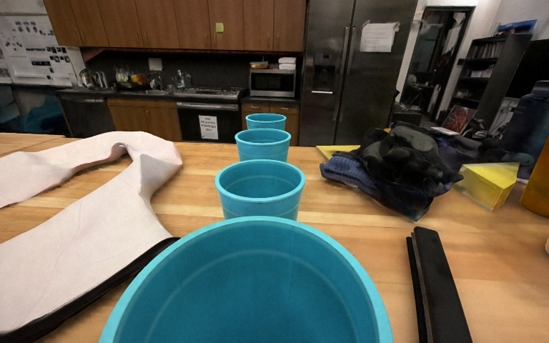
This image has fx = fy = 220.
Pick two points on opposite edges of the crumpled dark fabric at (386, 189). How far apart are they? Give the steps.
Real size ≈ 17.5 cm
Endpoints: (328, 161), (423, 207)
Apparent size = √((423 − 328)² + (207 − 161)²) = 106 px
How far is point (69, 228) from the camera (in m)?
0.28
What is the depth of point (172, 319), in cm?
8.1
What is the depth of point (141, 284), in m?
0.07
